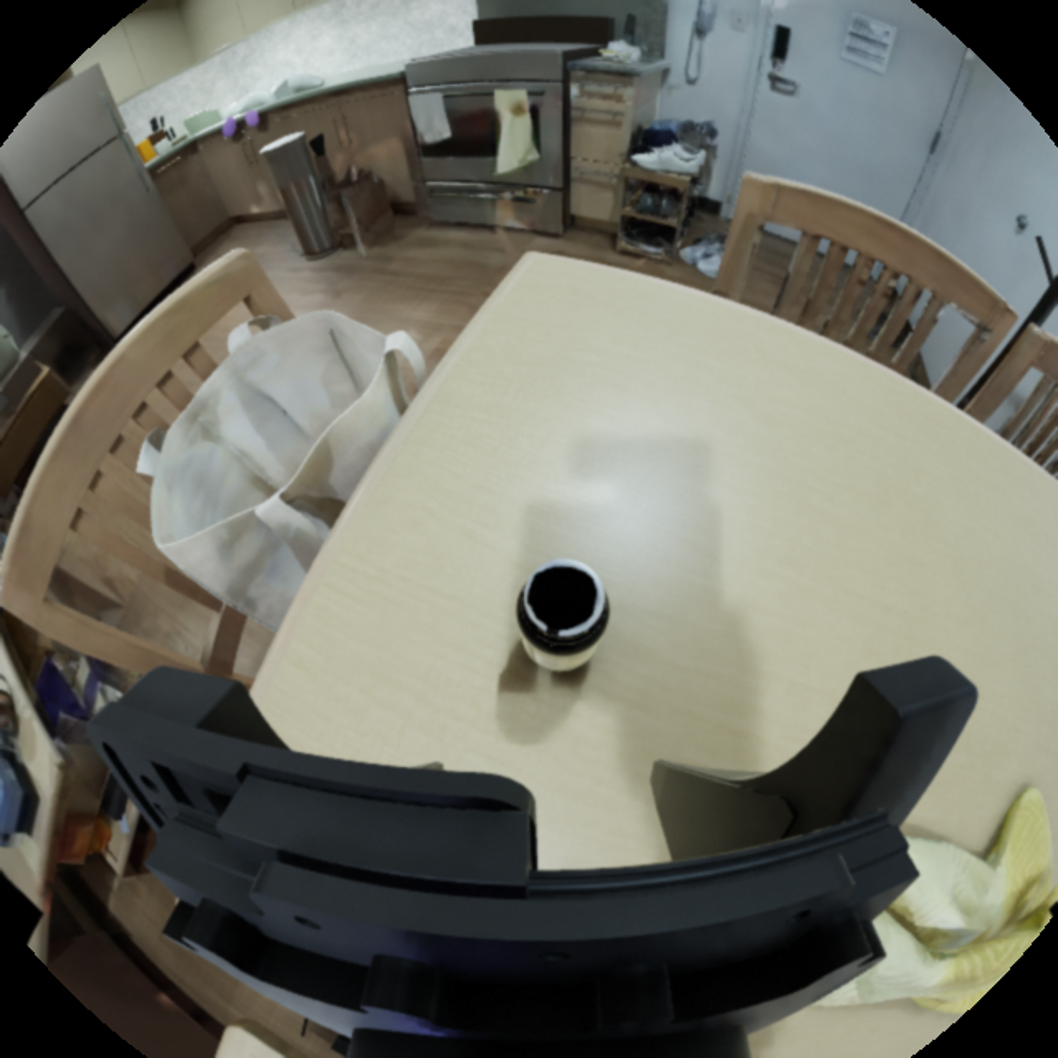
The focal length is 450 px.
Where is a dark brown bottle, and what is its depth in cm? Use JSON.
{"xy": [574, 622], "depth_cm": 27.6}
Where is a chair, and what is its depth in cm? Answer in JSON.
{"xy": [190, 313], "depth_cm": 35.4}
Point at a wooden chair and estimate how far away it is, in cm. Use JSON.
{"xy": [817, 223], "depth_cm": 42.0}
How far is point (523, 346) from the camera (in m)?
0.39
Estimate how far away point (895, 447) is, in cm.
33.0
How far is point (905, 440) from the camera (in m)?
0.33
